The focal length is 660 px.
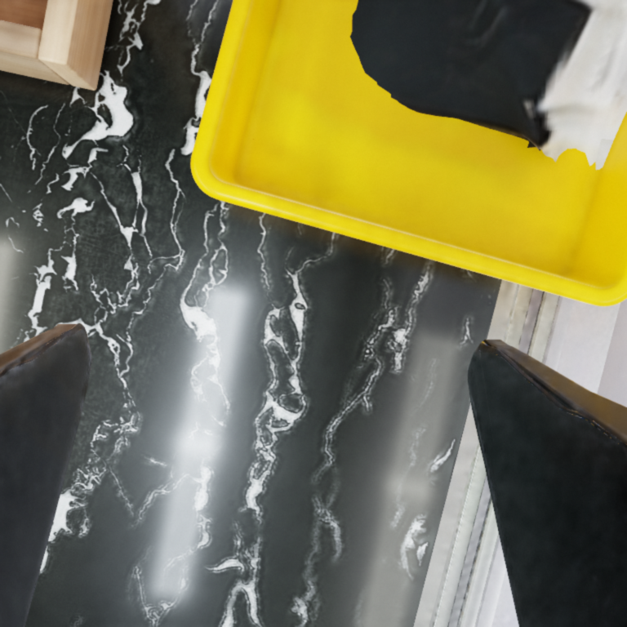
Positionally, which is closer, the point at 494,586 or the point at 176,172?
the point at 176,172

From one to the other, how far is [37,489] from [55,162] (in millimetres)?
333

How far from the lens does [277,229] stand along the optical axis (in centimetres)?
41.4

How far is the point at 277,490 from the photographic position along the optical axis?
16.74 inches

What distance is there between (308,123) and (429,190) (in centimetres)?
8.6

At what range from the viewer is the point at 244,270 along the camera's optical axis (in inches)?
16.37

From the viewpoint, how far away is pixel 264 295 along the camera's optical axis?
0.417m

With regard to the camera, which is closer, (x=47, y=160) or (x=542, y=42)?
(x=542, y=42)

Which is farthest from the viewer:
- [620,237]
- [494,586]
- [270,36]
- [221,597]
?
[494,586]

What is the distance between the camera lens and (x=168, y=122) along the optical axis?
41.0cm

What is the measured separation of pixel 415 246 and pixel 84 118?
222mm

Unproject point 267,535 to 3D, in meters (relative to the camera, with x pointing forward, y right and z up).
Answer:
(0.427, -0.030, -0.145)

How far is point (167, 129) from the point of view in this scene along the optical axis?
0.410 meters

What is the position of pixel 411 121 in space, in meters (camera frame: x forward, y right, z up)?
(0.408, 0.061, 0.119)

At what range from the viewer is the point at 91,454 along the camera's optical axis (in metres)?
0.422

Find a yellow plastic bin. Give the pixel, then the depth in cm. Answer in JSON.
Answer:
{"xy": [291, 157], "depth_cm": 40.9}

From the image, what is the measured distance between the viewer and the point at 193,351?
16.49 inches

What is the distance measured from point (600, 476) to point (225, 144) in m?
0.318
